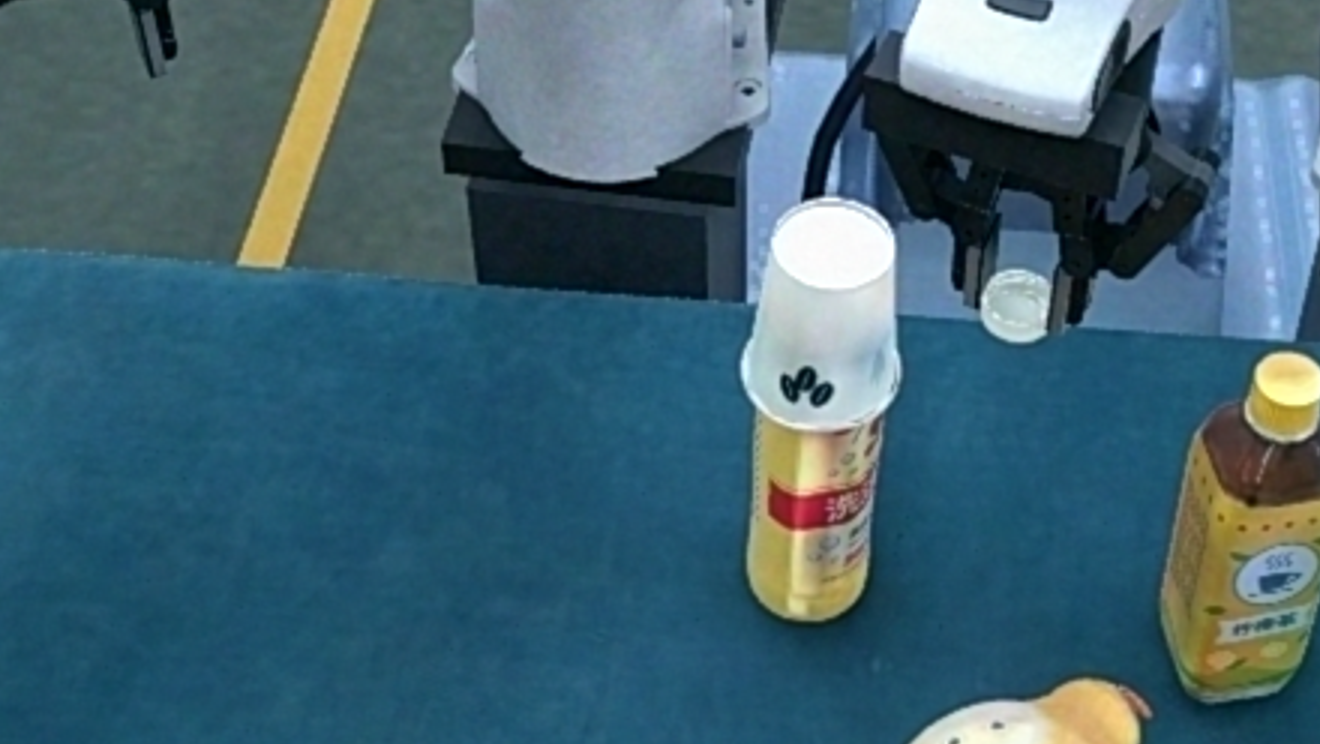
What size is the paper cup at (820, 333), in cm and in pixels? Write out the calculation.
Real size ≈ 10.2 cm
Opposite edges: (820, 201), (820, 431)
Size in the image = 431 − 201 = 230 px
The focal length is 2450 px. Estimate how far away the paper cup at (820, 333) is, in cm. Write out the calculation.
Distance from the camera = focal length × real size / size in the image = 2450 × 10.2 / 230 = 108.7 cm
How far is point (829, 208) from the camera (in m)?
1.064
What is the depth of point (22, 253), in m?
1.365
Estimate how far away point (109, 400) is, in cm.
129.1
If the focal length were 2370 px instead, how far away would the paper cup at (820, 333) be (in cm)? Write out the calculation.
Distance from the camera = focal length × real size / size in the image = 2370 × 10.2 / 230 = 105.1 cm
